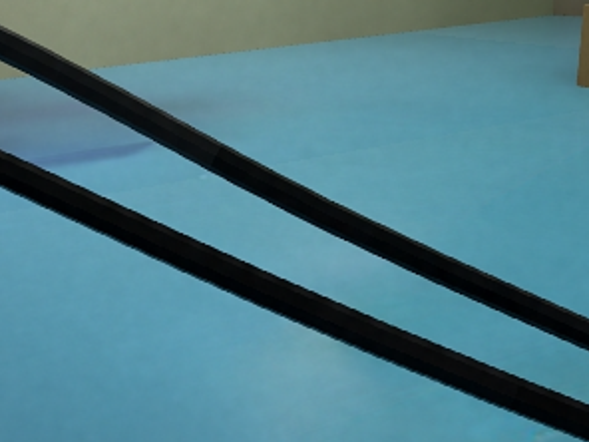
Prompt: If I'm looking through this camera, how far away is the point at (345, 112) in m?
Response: 2.04 m.

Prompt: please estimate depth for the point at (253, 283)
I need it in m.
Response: 0.13 m.

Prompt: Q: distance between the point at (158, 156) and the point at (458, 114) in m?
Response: 0.81 m.

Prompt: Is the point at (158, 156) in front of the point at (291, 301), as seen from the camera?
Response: No.

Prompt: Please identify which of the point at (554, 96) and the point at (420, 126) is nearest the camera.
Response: The point at (420, 126).

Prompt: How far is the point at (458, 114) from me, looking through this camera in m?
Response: 1.95 m.

